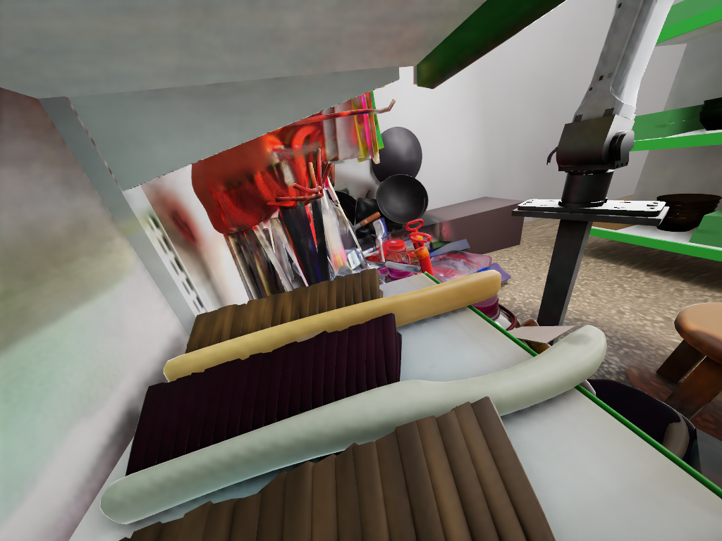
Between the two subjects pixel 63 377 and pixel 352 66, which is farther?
pixel 352 66

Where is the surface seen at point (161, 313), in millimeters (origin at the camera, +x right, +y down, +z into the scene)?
(-202, 44, 223)

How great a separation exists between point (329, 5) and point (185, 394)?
10.30 inches

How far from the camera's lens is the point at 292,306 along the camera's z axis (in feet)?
0.77

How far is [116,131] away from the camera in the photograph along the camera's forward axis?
17.9 cm

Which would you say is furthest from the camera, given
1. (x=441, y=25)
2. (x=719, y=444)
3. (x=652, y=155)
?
(x=652, y=155)

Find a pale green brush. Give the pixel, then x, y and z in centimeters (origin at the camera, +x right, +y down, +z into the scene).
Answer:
(247, 411), at (-7.4, 9.2, 14.3)

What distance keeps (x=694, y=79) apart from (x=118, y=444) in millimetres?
2120

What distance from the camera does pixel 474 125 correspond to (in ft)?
4.97

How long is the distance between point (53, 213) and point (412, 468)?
0.27 m

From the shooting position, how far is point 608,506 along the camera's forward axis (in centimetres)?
9.9

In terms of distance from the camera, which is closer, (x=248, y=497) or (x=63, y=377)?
(x=248, y=497)

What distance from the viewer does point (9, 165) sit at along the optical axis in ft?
0.44

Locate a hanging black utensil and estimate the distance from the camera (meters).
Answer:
(293,232), 0.333 meters

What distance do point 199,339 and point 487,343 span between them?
0.26 meters

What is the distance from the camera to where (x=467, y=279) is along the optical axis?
226 millimetres

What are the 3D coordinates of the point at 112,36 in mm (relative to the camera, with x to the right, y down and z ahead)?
(-129, -122, 115)

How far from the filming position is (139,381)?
7.14 inches

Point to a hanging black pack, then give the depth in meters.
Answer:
(323, 267), 0.357 meters

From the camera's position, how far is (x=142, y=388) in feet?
0.59
